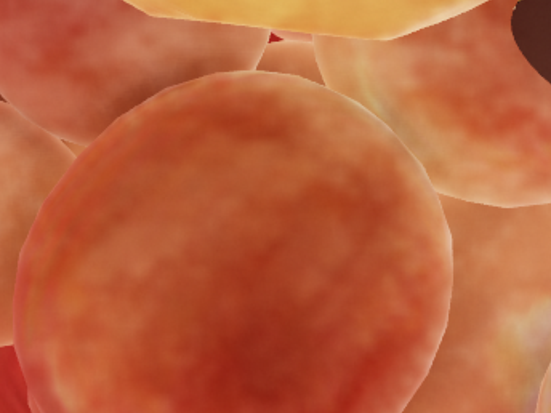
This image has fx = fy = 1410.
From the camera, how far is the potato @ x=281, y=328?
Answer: around 189 mm
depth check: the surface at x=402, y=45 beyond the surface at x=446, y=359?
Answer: no
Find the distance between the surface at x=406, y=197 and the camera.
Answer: around 201 mm
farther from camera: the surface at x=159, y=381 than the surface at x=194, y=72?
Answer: no
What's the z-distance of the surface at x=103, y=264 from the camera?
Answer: around 195 mm
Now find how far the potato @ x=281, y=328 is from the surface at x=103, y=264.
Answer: around 26 mm
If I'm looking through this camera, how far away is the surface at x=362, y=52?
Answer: around 212 mm
